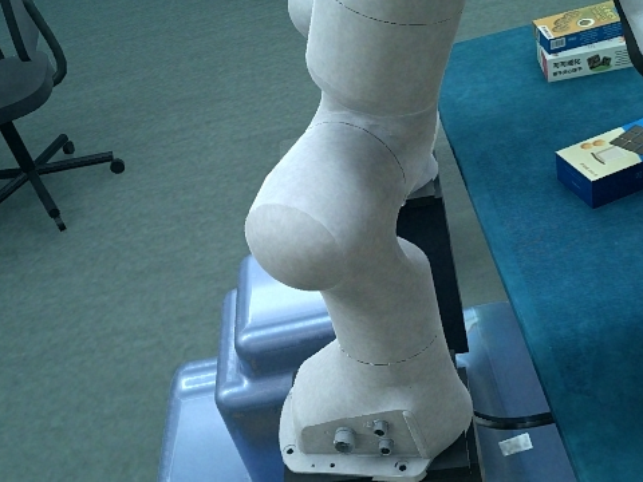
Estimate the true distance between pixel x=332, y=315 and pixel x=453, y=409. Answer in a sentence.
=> They're about 186 millimetres apart.
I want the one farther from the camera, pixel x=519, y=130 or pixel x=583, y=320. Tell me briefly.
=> pixel x=519, y=130
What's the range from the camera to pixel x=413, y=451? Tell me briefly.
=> Approximately 862 millimetres.
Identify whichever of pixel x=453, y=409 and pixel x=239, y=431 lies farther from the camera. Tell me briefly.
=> pixel x=239, y=431
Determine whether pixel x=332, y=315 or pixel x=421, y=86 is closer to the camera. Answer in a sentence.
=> The nearer one is pixel x=421, y=86.
